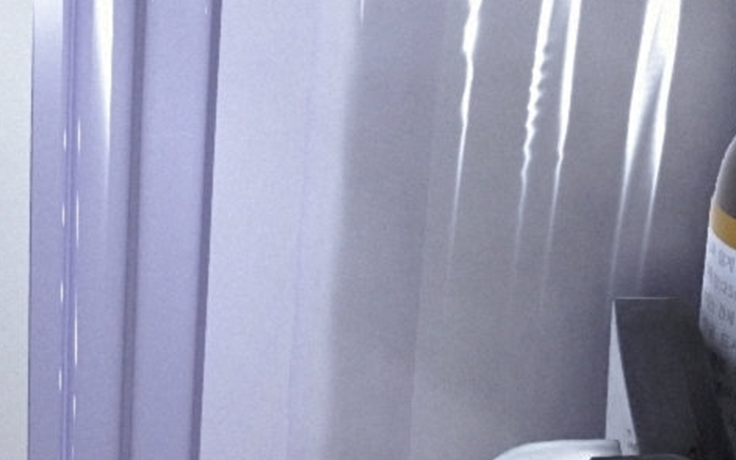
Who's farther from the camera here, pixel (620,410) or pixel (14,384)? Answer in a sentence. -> Pixel (14,384) is more distant.
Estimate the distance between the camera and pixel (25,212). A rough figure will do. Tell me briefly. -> 0.17 m, roughly.
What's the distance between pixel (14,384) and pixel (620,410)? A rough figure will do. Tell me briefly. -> Approximately 0.06 m.
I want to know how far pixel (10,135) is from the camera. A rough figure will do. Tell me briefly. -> Roughly 0.17 m from the viewpoint.
